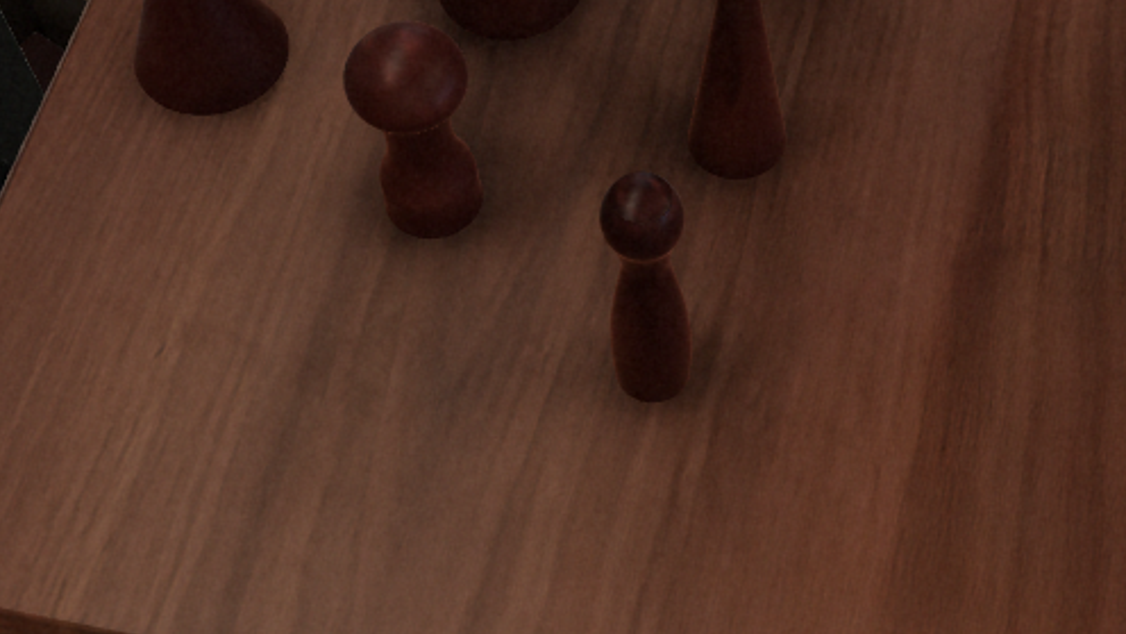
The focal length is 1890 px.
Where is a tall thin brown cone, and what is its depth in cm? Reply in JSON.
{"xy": [720, 132], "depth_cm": 45.6}
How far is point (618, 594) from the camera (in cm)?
41.9
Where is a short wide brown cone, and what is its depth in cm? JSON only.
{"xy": [207, 51], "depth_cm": 46.8}
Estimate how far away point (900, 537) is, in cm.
42.4
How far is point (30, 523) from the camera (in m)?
0.429
